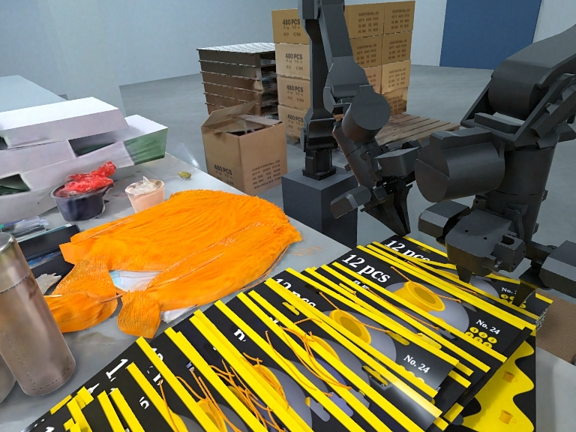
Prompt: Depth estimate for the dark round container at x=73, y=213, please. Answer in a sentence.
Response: The depth at the dark round container at x=73, y=213 is 0.811 metres.

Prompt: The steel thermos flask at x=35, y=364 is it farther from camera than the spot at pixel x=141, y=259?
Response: no

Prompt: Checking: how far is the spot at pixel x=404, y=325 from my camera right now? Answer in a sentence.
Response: The estimated depth of the spot at pixel x=404, y=325 from the camera is 0.416 metres.

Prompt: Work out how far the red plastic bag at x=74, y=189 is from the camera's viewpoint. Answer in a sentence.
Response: The red plastic bag at x=74, y=189 is at a depth of 0.807 metres.

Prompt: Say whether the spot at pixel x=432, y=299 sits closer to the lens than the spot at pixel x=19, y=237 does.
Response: yes

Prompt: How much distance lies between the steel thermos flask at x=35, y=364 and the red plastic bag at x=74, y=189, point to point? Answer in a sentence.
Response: Measured point to point, the steel thermos flask at x=35, y=364 and the red plastic bag at x=74, y=189 are 0.475 metres apart.

